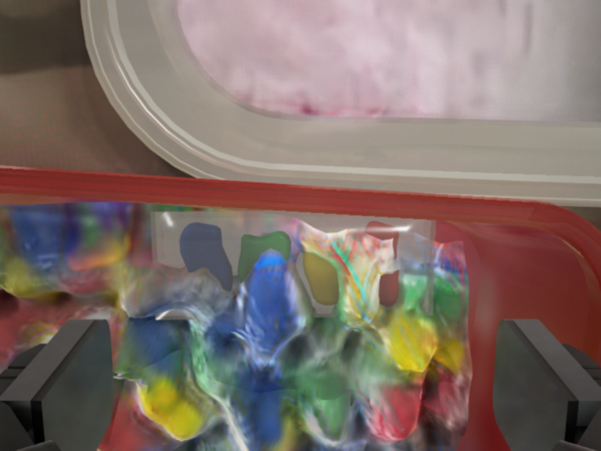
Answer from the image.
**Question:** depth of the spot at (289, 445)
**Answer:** 19.8cm

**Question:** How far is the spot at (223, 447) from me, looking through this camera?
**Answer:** 20.6cm

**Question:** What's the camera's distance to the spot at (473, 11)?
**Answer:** 18.3cm

